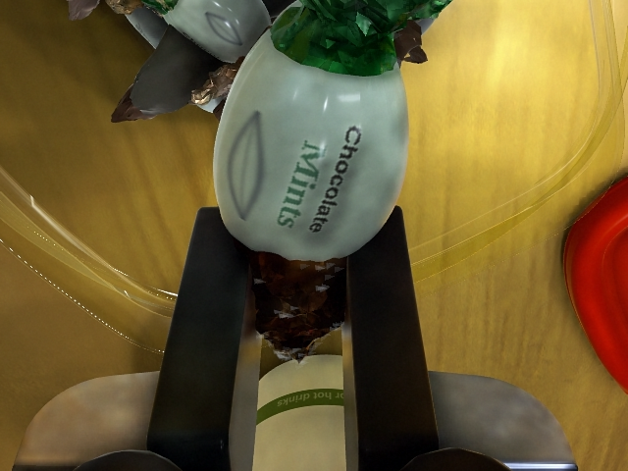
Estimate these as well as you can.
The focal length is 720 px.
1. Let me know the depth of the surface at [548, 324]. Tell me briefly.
Estimated at 9.9 in.
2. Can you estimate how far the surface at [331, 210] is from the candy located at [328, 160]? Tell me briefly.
Roughly 0.2 in.
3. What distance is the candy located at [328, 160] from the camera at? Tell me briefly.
I'd say 2.7 in.
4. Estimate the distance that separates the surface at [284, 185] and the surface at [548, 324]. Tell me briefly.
They're about 8.0 in apart.
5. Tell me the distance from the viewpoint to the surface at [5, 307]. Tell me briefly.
It's about 9.8 in away.
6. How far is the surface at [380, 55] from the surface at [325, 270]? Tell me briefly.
About 1.0 in apart.
